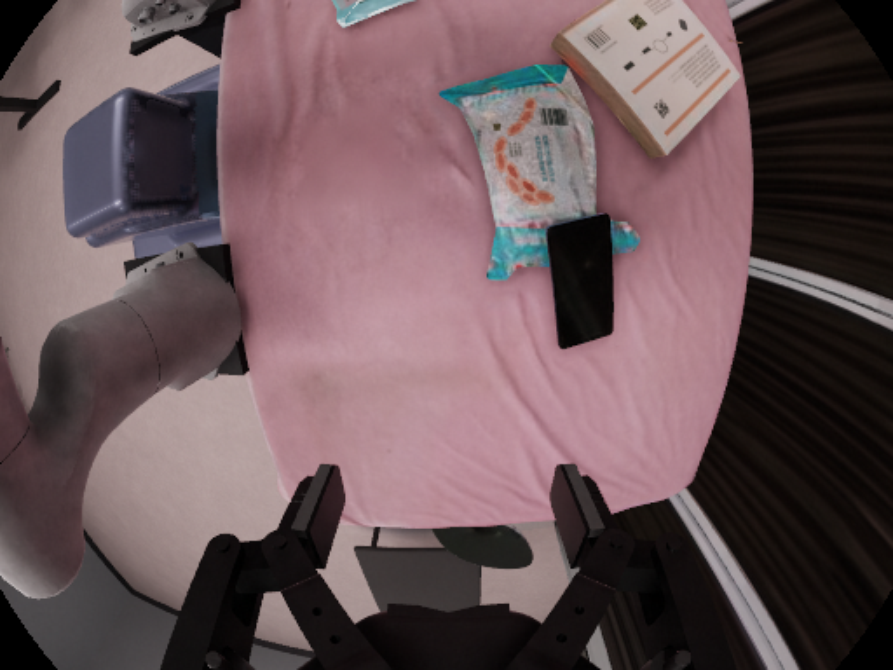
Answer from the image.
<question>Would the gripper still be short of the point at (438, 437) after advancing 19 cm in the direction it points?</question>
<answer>yep</answer>
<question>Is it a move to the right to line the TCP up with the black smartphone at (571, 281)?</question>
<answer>yep</answer>
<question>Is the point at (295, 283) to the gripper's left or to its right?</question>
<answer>With respect to the fingers, the point at (295, 283) is located on the left.</answer>
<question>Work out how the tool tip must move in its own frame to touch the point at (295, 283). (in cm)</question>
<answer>The TCP reaches the point at (295, 283) after a tool-frame translation of 17.8 cm to the left, 3.0 cm up and 27.5 cm forward.</answer>
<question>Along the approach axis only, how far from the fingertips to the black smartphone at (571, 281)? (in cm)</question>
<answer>The remaining forward travel before the fingers are even with the black smartphone at (571, 281) is 25.6 cm.</answer>
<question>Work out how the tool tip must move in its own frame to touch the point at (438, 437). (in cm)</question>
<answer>The hand-frame displacement from the fingertips to the point at (438, 437) is 1.1 cm to the left, 17.7 cm down and 27.6 cm forward.</answer>
